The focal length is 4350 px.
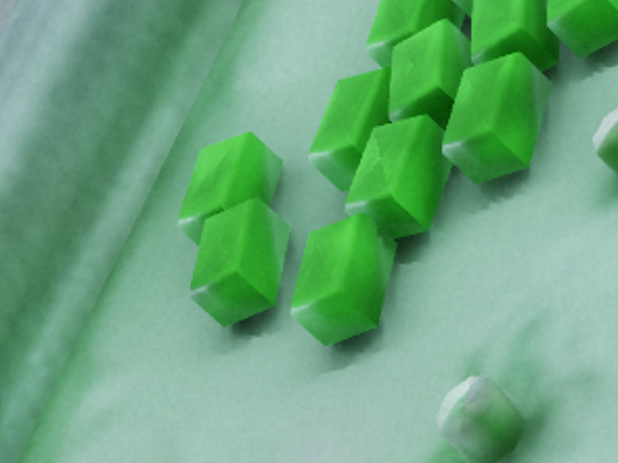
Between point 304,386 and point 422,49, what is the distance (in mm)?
49

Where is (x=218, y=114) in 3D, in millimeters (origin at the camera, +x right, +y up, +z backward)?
(-13, 17, -619)

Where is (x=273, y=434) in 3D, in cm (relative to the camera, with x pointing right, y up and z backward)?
(-0.5, -2.6, -56.0)

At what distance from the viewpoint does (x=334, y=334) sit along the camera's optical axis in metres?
0.56

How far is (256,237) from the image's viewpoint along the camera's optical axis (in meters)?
0.58

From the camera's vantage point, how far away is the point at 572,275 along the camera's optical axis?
537mm

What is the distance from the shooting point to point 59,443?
59.4 centimetres

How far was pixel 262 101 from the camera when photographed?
0.61 meters

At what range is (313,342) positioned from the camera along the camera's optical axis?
1.860 ft

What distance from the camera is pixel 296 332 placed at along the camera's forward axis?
57.1 centimetres

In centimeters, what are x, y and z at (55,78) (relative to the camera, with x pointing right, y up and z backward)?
(-3.6, 2.2, -62.0)

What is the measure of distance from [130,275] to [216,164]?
25 millimetres

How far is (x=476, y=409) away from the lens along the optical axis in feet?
1.71

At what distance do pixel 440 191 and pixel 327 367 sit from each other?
28mm

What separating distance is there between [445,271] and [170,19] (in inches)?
3.55

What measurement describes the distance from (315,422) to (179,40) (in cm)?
9.3

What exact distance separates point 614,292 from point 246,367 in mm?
64

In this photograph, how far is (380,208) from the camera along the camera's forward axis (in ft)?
1.85
